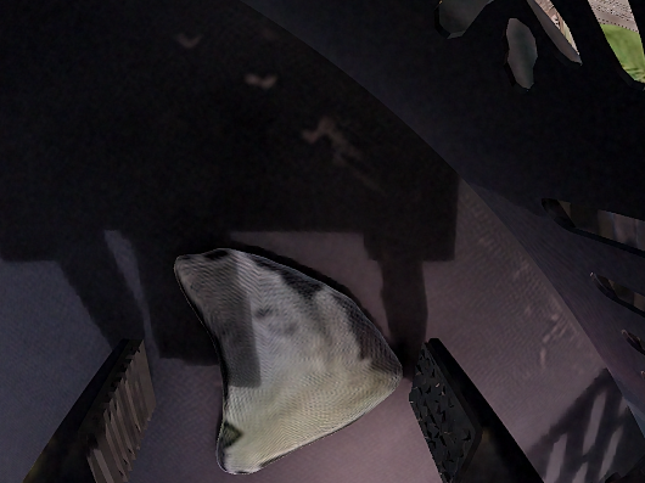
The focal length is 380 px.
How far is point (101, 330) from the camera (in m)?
0.113
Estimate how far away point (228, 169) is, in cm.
9.7
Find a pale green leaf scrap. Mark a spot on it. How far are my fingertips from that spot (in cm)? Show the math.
Where the fingertips would meet: pixel (280, 376), depth ≈ 10.9 cm
Pale green leaf scrap: pixel (309, 352), depth ≈ 10.8 cm
Forward = object depth − fingertip depth = 10.8 − 10.9 = -0.1 cm
Right of the fingertips ≈ 0.8 cm
Down from the fingertips ≈ -0.7 cm
Total distance = √(forward² + right² + down²) = √((-0.1)² + 0.8² + (-0.7)²) = 1.1 cm
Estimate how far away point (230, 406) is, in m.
0.115
